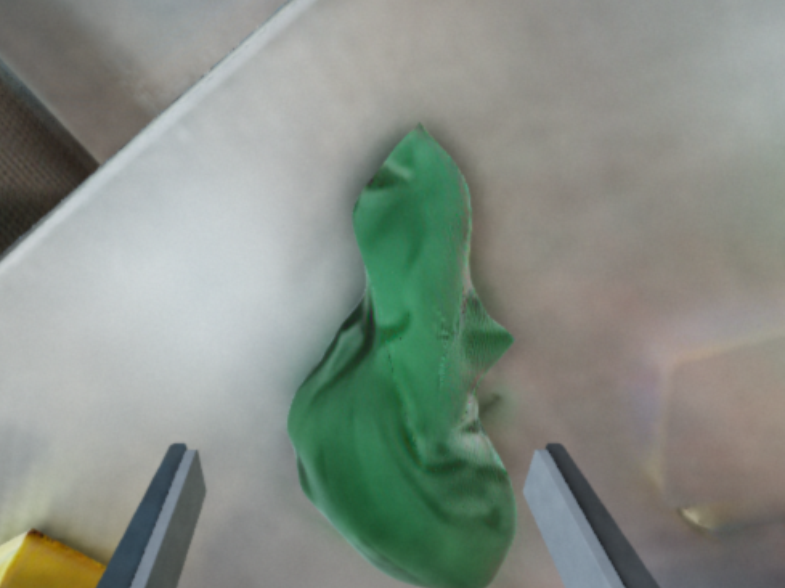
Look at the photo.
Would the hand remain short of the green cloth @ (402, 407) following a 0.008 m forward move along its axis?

yes

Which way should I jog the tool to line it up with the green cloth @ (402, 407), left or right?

right

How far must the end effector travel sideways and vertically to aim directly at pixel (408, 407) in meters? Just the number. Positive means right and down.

[0.014, -0.006]

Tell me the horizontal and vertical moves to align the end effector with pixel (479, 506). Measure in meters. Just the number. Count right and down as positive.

[0.042, 0.038]

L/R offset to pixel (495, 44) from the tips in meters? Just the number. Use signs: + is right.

0.042

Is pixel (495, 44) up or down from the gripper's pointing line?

up

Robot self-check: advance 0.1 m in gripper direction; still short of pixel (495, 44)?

no

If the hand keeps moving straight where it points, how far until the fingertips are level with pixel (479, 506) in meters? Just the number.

0.016

